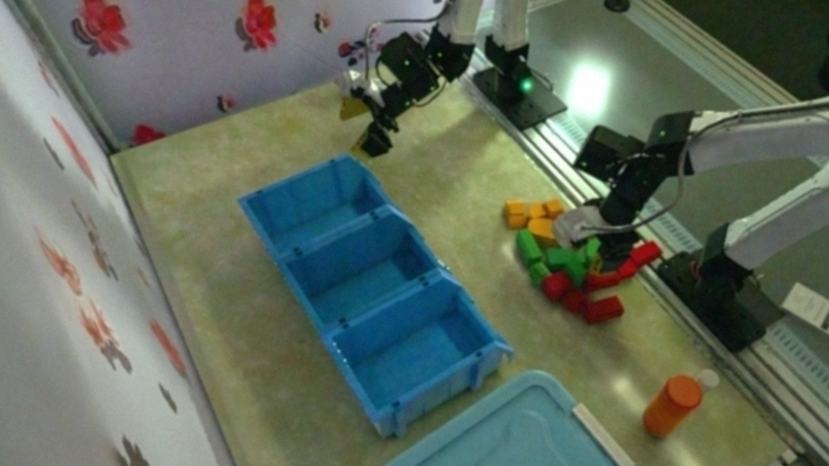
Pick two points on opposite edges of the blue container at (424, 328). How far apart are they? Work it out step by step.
True size ≈ 17.4 cm
Opposite edges: (389, 300), (449, 397)
Apparent size = √((449 − 389)² + (397 − 300)²) = 114 px
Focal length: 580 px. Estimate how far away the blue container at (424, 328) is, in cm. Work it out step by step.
Distance = focal length × true size / apparent size = 580 × 17.4 / 114 = 88.5 cm
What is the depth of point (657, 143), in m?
0.761
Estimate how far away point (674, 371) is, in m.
0.938
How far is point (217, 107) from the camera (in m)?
1.268
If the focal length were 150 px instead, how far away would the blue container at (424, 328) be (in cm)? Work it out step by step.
Distance = focal length × true size / apparent size = 150 × 17.4 / 114 = 22.9 cm
